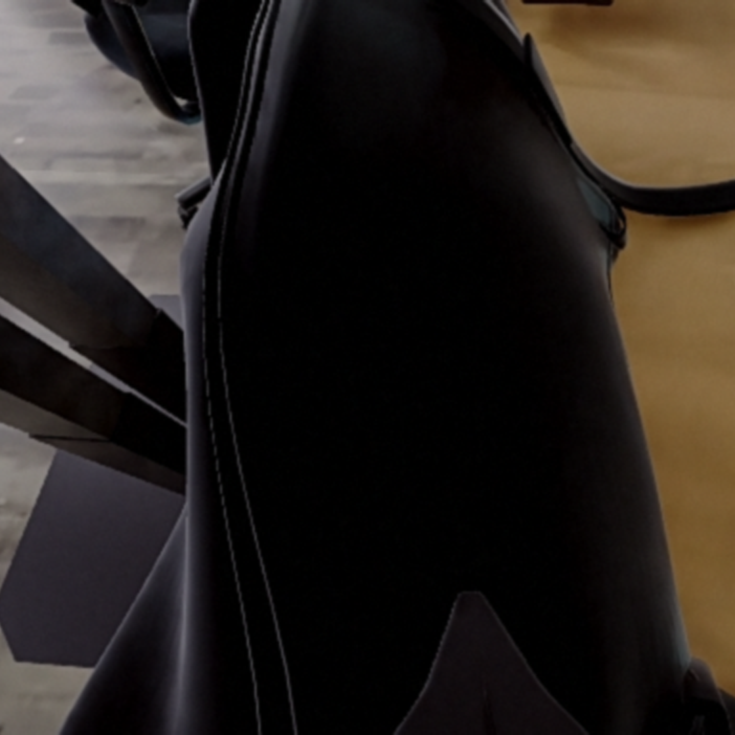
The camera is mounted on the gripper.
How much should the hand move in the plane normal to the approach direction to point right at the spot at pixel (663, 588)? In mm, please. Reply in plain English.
Aligning the claw with the spot at pixel (663, 588) in the end effector's frame takes 67 mm right and 40 mm down.
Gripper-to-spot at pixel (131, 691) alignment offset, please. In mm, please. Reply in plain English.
To center the spot at pixel (131, 691) on the tool axis, the gripper moves 89 mm left and 46 mm down.
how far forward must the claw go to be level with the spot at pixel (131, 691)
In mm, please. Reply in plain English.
The approach depth from the fingertips to the spot at pixel (131, 691) is about 22 mm.
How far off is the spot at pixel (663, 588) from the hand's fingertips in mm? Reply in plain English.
The separation between the fingertips and the spot at pixel (663, 588) measures 95 mm.
